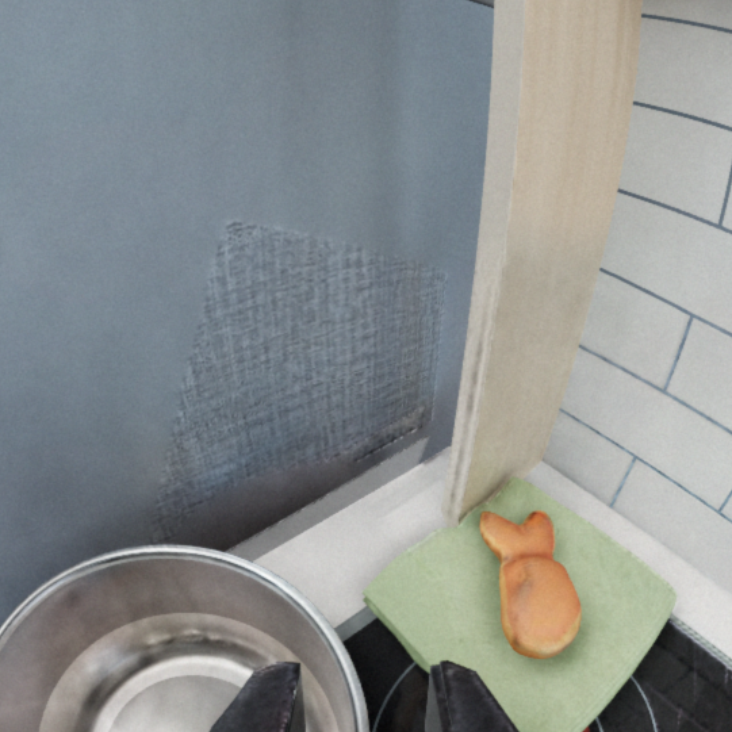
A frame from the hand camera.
How far does the orange fish near [545, 590] sit to either side of the jaws?
a: left: 6.3 cm
b: right: 6.3 cm
b

How far does the surface at [268, 225] sit to either side of the jaws?
a: left: 4.5 cm
b: right: 4.5 cm
a

How far does the surface at [475, 4] sit to either side of the jaws?
a: right: 6.7 cm
b: left: 6.7 cm
a

